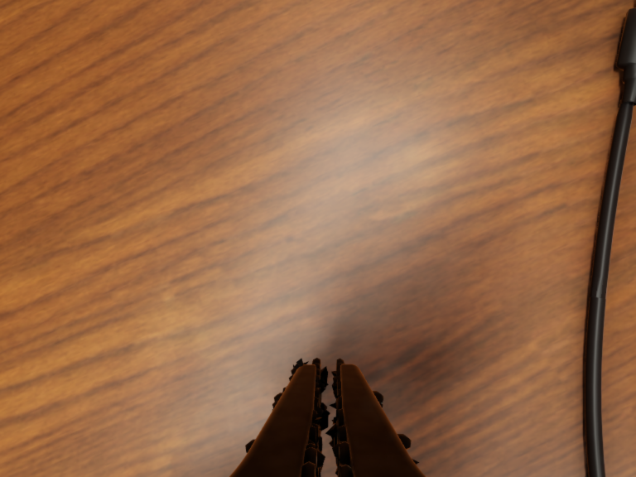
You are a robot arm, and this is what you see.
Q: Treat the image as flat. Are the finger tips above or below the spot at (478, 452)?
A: Above.
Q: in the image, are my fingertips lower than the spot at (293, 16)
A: Yes.
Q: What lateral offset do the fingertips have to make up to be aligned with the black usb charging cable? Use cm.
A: 8.0 centimeters to the right.
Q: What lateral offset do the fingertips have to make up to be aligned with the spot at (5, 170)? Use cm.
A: 10.8 centimeters to the left.
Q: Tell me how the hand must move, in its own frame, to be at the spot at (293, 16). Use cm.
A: 1.2 centimeters to the left, 5.9 centimeters up, 11.0 centimeters forward.
